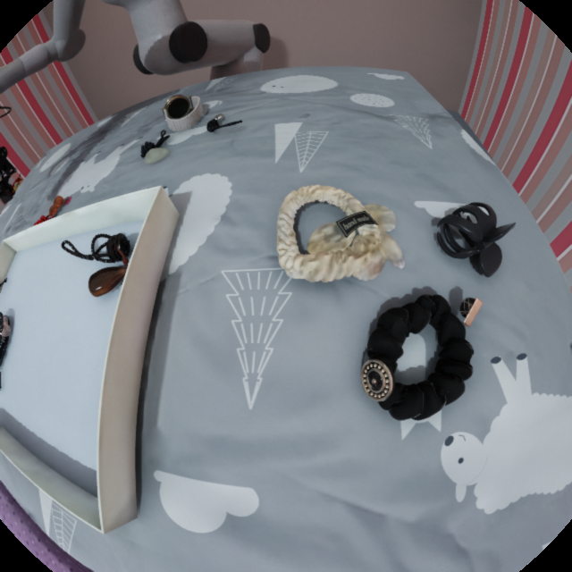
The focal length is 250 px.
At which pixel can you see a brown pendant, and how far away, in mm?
(113, 245), 170 mm

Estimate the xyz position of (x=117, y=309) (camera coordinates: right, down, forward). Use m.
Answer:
(-0.097, 0.014, 0.124)

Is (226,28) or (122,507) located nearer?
(122,507)

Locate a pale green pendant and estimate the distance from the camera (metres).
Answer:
(157,154), 0.245 metres

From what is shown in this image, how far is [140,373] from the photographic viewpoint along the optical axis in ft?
0.459

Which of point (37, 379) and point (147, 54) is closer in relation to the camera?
point (37, 379)

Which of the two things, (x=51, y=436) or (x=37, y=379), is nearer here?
(x=51, y=436)

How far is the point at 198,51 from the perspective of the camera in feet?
1.183

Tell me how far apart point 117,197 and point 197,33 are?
492mm

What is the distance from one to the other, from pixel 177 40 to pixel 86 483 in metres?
0.664

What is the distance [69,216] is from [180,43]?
0.431 meters

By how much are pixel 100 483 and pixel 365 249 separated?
20.1 cm

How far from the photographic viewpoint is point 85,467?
0.355 ft

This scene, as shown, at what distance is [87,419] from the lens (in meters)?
0.125

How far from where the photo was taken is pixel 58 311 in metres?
0.169

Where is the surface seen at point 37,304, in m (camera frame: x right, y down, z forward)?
(-0.263, 0.019, 0.178)

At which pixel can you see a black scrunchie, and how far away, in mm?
(423,392), 102 mm

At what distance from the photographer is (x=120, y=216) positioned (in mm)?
195

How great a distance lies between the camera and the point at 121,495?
0.091 metres

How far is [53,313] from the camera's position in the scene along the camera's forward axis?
169 mm
